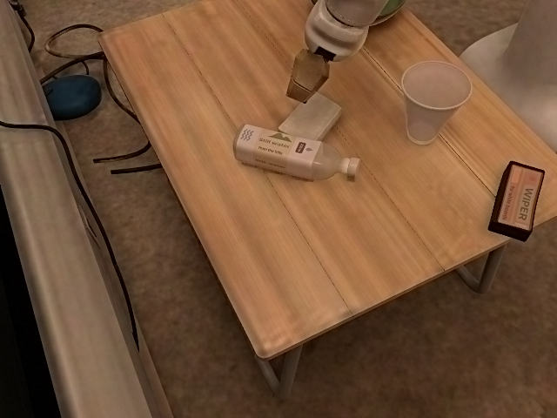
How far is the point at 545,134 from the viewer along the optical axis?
3.943 feet

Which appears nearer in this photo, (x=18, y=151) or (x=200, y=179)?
(x=200, y=179)

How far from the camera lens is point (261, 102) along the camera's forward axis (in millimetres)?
1013

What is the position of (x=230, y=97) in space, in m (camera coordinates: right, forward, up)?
(-0.092, 1.023, 0.212)

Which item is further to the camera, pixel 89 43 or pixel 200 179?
pixel 89 43

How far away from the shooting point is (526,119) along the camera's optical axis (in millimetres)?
1226

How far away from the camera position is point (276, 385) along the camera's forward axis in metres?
1.129

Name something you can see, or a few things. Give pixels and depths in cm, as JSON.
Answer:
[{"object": "white bottle", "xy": [266, 151], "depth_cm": 87.8}, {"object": "plastic cup", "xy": [447, 91], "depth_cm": 90.1}]

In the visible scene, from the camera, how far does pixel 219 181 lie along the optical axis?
0.910 metres

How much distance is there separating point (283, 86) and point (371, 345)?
1.972 feet

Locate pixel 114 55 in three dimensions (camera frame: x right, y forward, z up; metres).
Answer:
(-0.339, 1.107, 0.317)

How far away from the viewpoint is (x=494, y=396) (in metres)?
1.129

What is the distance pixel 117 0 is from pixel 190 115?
48.07 inches

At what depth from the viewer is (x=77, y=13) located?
1.943 meters

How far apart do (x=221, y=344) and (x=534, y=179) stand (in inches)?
29.12

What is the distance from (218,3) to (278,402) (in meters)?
0.883

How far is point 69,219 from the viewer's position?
924mm

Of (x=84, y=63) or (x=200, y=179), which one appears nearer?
(x=200, y=179)
